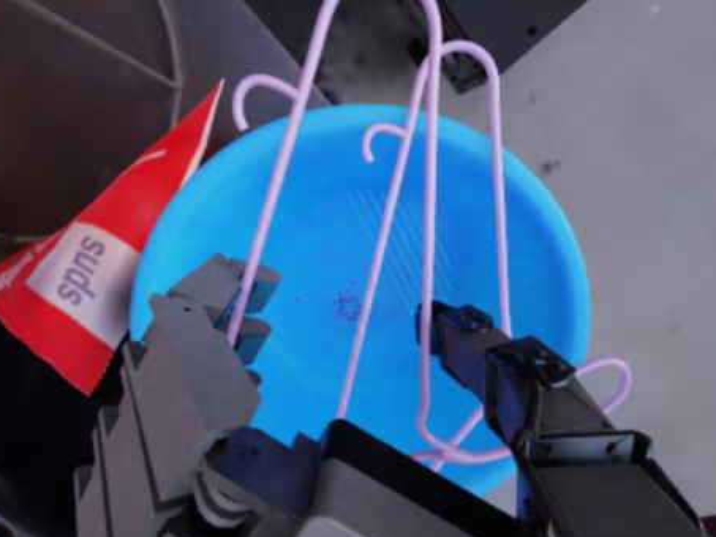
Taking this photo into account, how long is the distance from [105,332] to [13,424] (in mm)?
152

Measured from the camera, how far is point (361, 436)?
0.394 ft

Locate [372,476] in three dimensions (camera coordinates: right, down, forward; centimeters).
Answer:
(0.4, 5.9, 10.8)

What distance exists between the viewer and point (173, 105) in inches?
14.31

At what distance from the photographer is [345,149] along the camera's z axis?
28.5cm

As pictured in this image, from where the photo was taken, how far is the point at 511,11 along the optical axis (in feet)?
1.29

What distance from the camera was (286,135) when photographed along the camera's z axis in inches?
6.48

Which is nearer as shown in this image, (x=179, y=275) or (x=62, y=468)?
(x=179, y=275)

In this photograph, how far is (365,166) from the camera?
0.35 metres

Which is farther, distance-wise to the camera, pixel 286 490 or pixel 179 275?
pixel 179 275

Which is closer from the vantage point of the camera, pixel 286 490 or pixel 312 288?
pixel 286 490

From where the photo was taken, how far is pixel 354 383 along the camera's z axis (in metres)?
0.46

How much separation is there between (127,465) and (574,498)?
0.14 meters

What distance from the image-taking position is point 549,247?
0.28 metres

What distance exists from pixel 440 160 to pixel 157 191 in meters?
0.23

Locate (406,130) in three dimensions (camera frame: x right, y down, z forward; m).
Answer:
(0.033, -0.091, 0.238)

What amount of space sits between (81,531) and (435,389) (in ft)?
1.12
